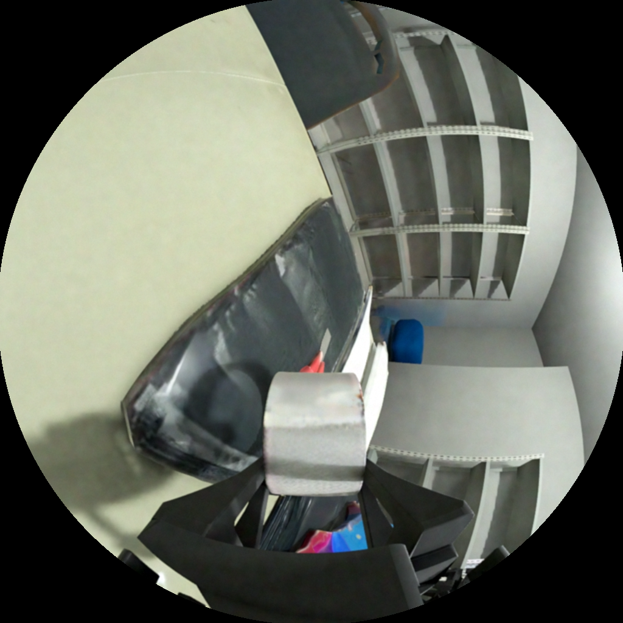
Tell me: the tape roll located at x=302, y=453 or the spot at pixel x=185, y=435, which is nearer the camera?
Answer:
The tape roll located at x=302, y=453
From this vantage point, how far off is the spot at pixel x=300, y=437? A rough figure will do.
Answer:
About 0.09 m
Determine whether the red scissors located at x=319, y=368 is positioned at a distance of less than 0.2 m from the camera. Yes or no?
Answer:
No
